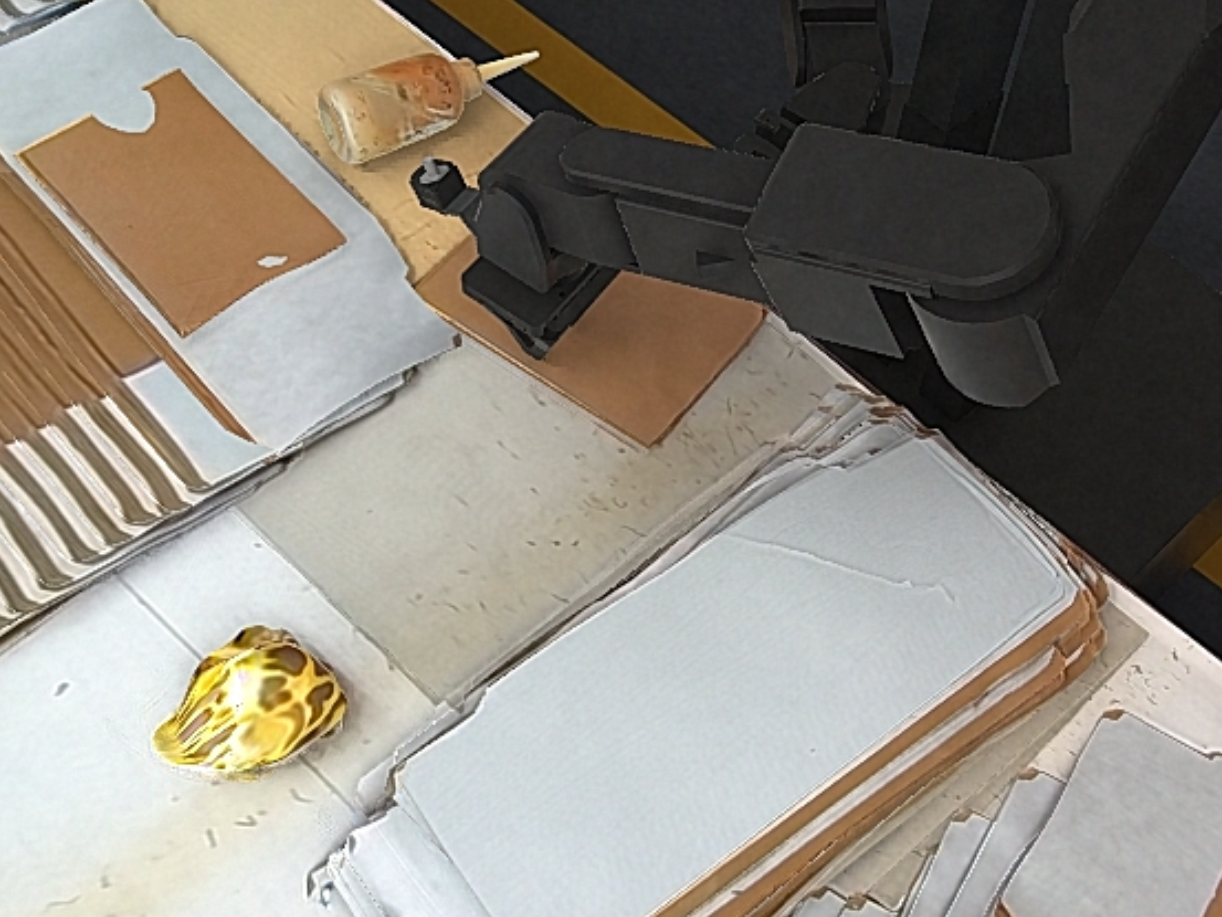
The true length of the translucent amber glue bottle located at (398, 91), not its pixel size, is 11 cm.
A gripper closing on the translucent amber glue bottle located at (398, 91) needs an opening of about 6 cm.
